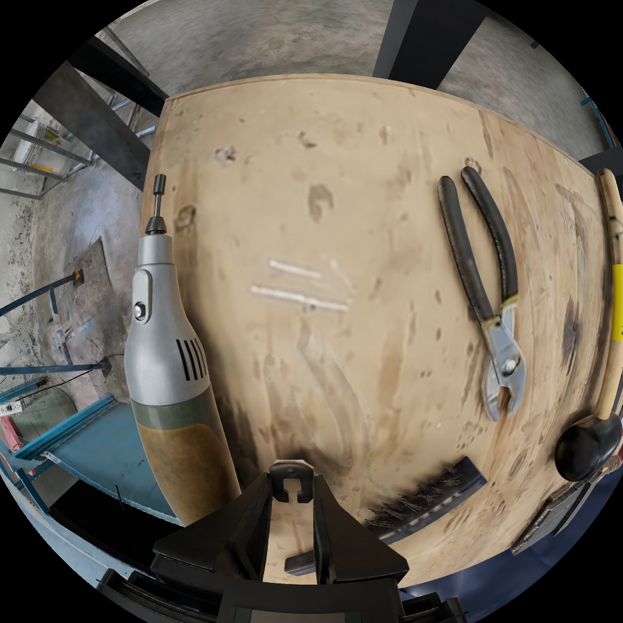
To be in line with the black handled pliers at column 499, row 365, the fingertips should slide 0.12 metres to the right.
